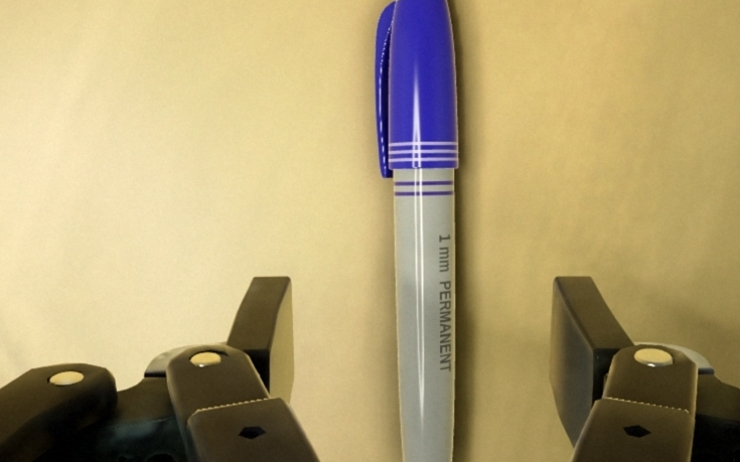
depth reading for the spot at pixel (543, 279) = 25.6 cm
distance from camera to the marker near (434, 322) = 24.1 cm
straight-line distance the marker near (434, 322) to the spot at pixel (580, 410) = 9.2 cm
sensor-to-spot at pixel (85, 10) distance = 25.6 cm
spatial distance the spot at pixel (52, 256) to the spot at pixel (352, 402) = 9.1 cm
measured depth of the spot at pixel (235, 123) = 25.6 cm
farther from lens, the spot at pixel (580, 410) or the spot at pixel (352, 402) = the spot at pixel (352, 402)
